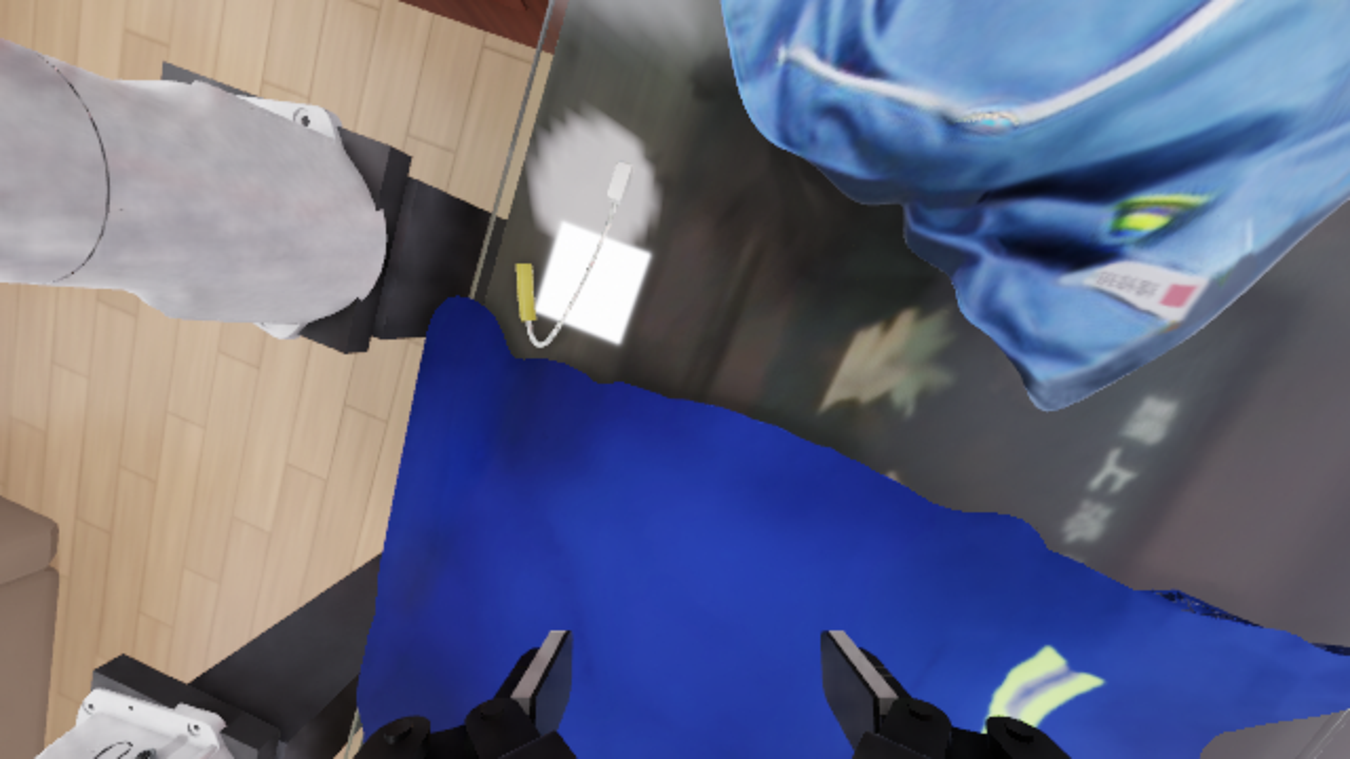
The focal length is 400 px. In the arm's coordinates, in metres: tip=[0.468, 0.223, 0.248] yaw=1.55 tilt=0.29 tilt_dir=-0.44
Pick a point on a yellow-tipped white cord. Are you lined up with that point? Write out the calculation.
Yellow-tipped white cord: pixel (524, 277)
Where the gripper would land: (711, 467)
Gap right in the image ~ -0.148 m
Gap up in the image ~ 0.150 m
Image right, in the arm's axes = (cos(yaw), sin(yaw)) = (cos(1.55), sin(1.55)) = (0.021, 1.000)
Image up, in the arm's axes = (-sin(yaw), cos(yaw)) = (-1.000, 0.021)
Move = gap right * image right + gap up * image up = -0.148 * (0.021, 1.000) + 0.150 * (-1.000, 0.021) = (-0.153, -0.145) m
Target = tip + move = (0.468, 0.223) + (-0.153, -0.145) = (0.315, 0.078) m
Length of the move = sqrt((-0.153)**2 + (-0.145)**2) = 0.211 m
Lined up (within 0.02 m)? 0.211 >= 0.02, so no
